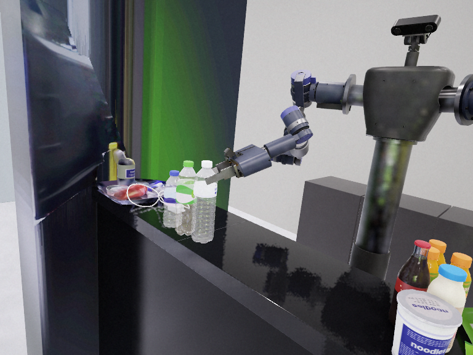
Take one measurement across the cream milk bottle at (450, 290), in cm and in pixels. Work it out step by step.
Actual size ≈ 4.0 cm
Endpoints: (445, 300), (457, 281)
Size in pixels = √((457 − 445)² + (300 − 281)²) = 22 px
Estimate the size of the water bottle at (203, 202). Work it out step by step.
Actual size ≈ 21.7 cm
Endpoints: (201, 242), (206, 167)
Size in pixels = √((206 − 201)² + (242 − 167)²) = 75 px
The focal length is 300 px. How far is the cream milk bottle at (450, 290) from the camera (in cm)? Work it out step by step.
Depth = focal length × actual size / size in pixels = 300 × 4.0 / 22 = 54.5 cm
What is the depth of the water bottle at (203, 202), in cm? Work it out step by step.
Depth = focal length × actual size / size in pixels = 300 × 21.7 / 75 = 86.8 cm
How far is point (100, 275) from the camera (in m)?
1.428
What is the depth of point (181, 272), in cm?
92.5
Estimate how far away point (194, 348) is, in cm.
91.6
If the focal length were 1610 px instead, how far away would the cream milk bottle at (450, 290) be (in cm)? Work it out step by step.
Depth = focal length × actual size / size in pixels = 1610 × 4.0 / 22 = 292.7 cm
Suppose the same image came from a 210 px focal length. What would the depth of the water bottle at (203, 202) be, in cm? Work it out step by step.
Depth = focal length × actual size / size in pixels = 210 × 21.7 / 75 = 60.8 cm
